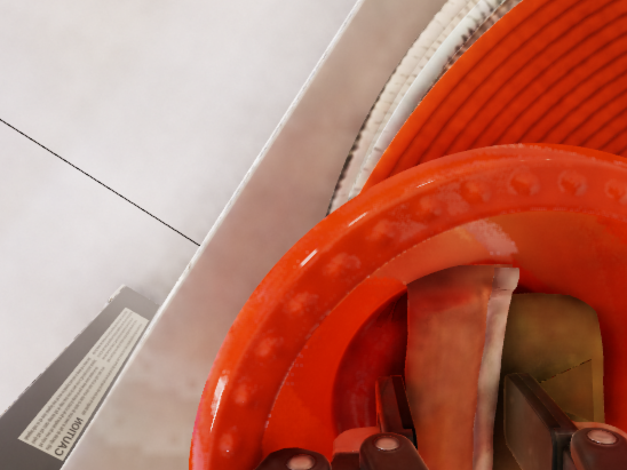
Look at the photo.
Query: Camera-to-pixel (438, 138) range? Answer in inches.
Result: 6.2 inches
Query: Camera-to-pixel (97, 141) range? Answer in inches.
Result: 17.8 inches
Query: Camera-to-pixel (469, 389) range? Answer in inches.
Result: 6.3 inches
Query: Camera-to-pixel (446, 184) range? Answer in inches.
Result: 4.4 inches
